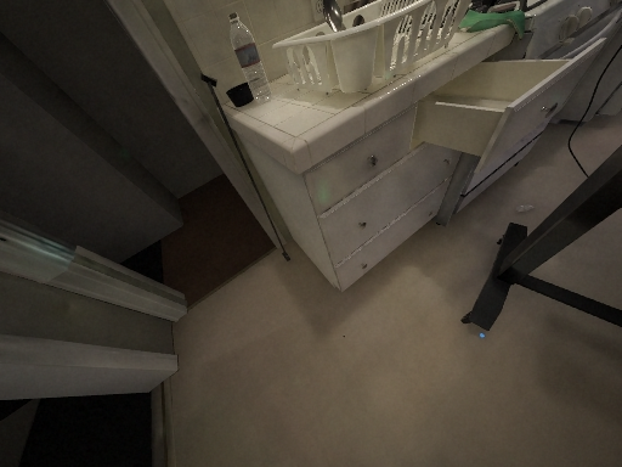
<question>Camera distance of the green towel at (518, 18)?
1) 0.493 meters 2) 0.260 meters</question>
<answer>1</answer>
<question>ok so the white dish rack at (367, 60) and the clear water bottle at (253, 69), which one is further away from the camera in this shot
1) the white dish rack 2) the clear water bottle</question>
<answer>2</answer>
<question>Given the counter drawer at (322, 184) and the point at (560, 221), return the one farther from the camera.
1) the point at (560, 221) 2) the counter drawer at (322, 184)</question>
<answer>1</answer>
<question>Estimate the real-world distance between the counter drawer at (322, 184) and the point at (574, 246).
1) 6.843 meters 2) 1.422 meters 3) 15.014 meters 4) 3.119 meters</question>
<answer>2</answer>
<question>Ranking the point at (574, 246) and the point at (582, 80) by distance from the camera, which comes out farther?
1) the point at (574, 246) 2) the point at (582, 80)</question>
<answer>2</answer>
